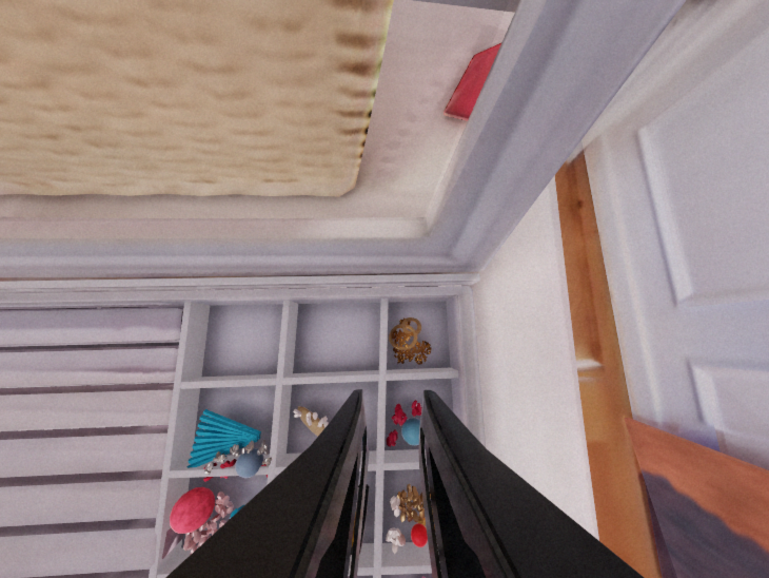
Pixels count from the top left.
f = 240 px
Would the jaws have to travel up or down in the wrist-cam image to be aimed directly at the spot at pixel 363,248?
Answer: up
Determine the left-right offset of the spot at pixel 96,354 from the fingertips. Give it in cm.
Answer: left 15.6
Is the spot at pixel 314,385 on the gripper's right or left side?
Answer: left
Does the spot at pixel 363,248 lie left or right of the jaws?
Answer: left
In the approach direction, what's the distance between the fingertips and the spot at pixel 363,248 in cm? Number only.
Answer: 4.9
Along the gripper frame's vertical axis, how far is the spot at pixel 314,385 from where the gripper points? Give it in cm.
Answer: down 3.2
